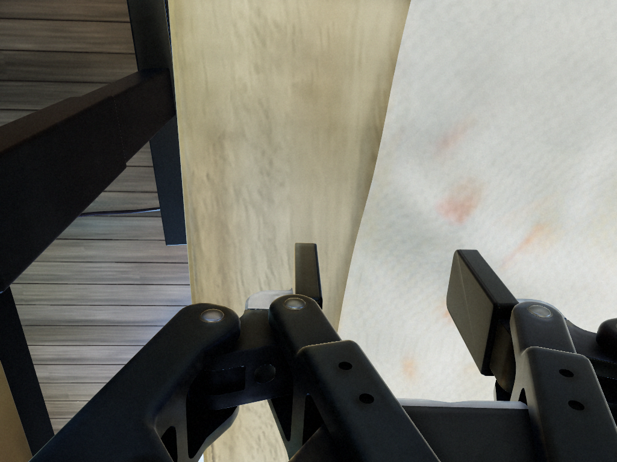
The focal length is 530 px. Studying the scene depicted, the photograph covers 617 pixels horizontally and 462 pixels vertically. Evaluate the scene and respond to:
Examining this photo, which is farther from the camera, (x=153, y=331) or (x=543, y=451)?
(x=153, y=331)

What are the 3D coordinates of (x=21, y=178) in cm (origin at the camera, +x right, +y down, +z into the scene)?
(-22.2, -4.0, 40.8)

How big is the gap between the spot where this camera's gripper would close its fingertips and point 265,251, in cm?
7.2

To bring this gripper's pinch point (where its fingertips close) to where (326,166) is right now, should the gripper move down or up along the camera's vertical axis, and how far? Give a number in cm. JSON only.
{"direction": "up", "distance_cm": 3.9}

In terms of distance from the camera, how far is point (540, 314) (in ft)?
0.40

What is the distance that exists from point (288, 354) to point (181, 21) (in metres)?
0.14

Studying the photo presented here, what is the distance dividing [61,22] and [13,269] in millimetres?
795

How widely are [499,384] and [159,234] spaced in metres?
1.12

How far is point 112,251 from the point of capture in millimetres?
1201

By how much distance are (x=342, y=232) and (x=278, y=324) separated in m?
0.12

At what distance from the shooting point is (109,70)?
3.432 ft

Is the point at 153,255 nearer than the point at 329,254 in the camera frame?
No

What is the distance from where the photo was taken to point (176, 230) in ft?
3.49

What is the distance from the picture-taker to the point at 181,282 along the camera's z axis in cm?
123.9

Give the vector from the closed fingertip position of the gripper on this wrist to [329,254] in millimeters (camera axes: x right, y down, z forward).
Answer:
(-14, -3, 59)

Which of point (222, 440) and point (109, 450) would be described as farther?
point (222, 440)

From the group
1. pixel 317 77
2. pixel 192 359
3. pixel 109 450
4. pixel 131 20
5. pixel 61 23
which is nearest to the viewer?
pixel 109 450

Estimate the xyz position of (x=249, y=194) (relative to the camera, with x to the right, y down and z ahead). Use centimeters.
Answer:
(-2.4, -1.5, 21.8)

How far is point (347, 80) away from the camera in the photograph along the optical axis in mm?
201

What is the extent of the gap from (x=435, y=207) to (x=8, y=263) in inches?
12.54

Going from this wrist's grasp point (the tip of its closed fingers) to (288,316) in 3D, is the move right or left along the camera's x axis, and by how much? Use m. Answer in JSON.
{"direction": "left", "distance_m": 0.028}

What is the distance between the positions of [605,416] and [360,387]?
0.04 metres

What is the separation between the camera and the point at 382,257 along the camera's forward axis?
0.754 ft

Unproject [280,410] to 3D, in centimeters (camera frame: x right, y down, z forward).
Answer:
(-0.6, 4.1, 12.1)

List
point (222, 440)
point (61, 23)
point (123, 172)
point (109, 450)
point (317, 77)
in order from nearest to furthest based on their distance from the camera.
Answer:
point (109, 450), point (317, 77), point (222, 440), point (61, 23), point (123, 172)

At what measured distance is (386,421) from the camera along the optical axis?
0.08m

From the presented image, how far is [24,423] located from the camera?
1.346ft
